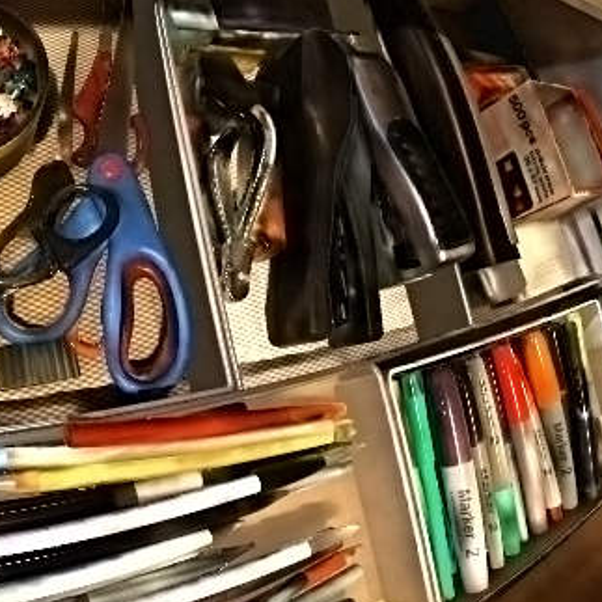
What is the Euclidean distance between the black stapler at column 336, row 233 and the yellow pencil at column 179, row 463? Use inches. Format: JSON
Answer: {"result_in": 5.4}
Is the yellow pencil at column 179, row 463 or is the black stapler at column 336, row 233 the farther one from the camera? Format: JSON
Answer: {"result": "black stapler"}
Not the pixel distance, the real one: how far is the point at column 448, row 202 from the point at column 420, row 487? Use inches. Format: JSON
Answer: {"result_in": 5.9}
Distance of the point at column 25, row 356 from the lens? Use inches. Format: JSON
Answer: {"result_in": 8.5}
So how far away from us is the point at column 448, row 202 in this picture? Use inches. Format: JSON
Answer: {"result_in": 11.1}
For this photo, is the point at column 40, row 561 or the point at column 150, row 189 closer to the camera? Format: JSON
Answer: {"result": "point at column 40, row 561"}
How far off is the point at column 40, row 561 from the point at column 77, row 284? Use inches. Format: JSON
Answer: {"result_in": 4.6}
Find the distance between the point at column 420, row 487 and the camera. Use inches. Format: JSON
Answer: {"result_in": 10.9}
